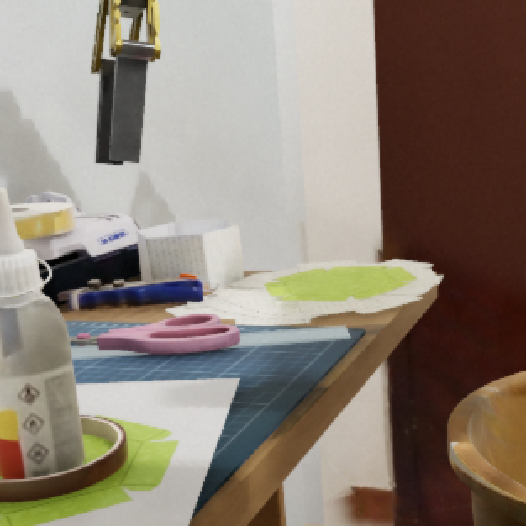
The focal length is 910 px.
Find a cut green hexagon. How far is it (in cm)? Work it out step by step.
Position in the image: (320, 281)
Opposite edges: (265, 283), (411, 283)
Size in the image = 411 - 265 = 146 px
Real size ≈ 13.7 cm
Depth = focal length * real size / size in the image = 910 * 13.7 / 146 = 85.4 cm
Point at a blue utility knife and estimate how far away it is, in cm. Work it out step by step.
Position in the image: (91, 294)
Opposite edges: (57, 297), (203, 288)
Size in the image = sqrt((203 - 57)^2 + (297 - 288)^2) = 146 px
Real size ≈ 13.1 cm
Depth = focal length * real size / size in the image = 910 * 13.1 / 146 = 81.7 cm
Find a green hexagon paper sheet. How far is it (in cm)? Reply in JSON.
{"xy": [175, 431], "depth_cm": 48.8}
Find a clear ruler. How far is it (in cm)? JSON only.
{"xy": [298, 335], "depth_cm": 66.0}
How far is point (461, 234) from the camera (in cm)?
168.1
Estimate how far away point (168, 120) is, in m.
1.335
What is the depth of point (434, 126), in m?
1.649
